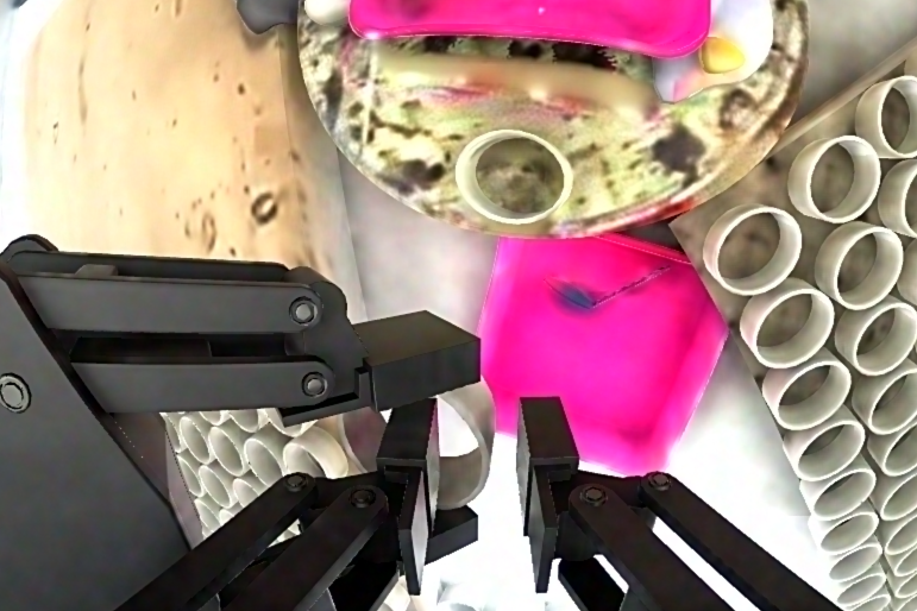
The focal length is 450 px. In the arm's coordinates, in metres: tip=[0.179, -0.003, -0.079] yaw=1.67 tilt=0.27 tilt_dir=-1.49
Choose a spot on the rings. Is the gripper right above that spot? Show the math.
Rings: at (865, 592)
Spot straight below the gripper: (486, 419)
Offset right in the picture ≈ 0.209 m
Offset up in the picture ≈ -0.163 m
Picture right, in the arm's axes = (cos(yaw), sin(yaw)) = (cos(1.67), sin(1.67)) = (-0.099, 0.995)
Picture up, in the arm's axes = (-sin(yaw), cos(yaw)) = (-0.995, -0.099)
Move = offset right × picture right + offset up × picture up = 0.209 × (-0.099, 0.995) + (-0.163) × (-0.995, -0.099) = (0.141, 0.224) m
Goal = tip + move = (0.179, -0.003) + (0.141, 0.224) = (0.320, 0.221) m
Length of the move = √(0.141² + 0.224²) = 0.265 m
Lined up (within 0.02 m)? 0.265 ≥ 0.02, so no
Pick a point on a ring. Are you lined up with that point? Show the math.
Ring: at (464, 608)
Spot straight below the gripper: (486, 419)
Offset right in the picture ≈ -0.043 m
Offset up in the picture ≈ -0.255 m
Picture right, in the arm's axes = (cos(yaw), sin(yaw)) = (cos(1.67), sin(1.67)) = (-0.099, 0.995)
Picture up, in the arm's axes = (-sin(yaw), cos(yaw)) = (-0.995, -0.099)
Move = offset right × picture right + offset up × picture up = -0.043 × (-0.099, 0.995) + (-0.255) × (-0.995, -0.099) = (0.258, -0.018) m
Goal = tip + move = (0.179, -0.003) + (0.258, -0.018) = (0.437, -0.021) m
Length of the move = √(0.258² + (-0.018)²) = 0.259 m
Lined up (within 0.02 m)? 0.259 ≥ 0.02, so no
